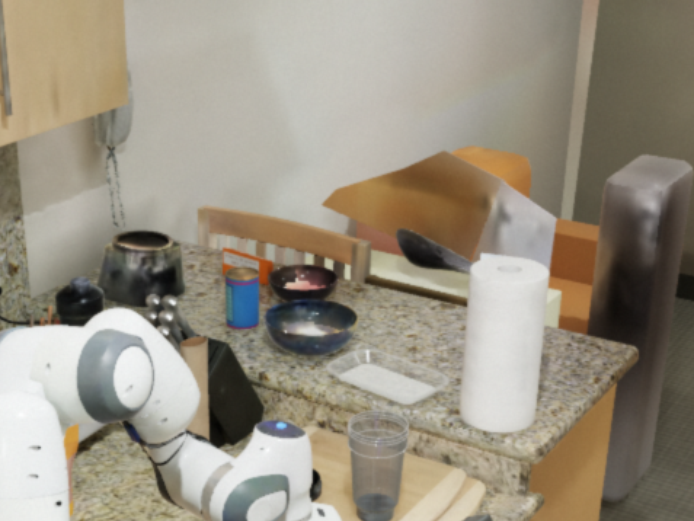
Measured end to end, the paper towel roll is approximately 1.0 feet.
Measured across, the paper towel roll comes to 0.4 feet.
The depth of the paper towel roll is 7.4 feet.
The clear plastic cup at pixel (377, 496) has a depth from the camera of 7.2 feet.
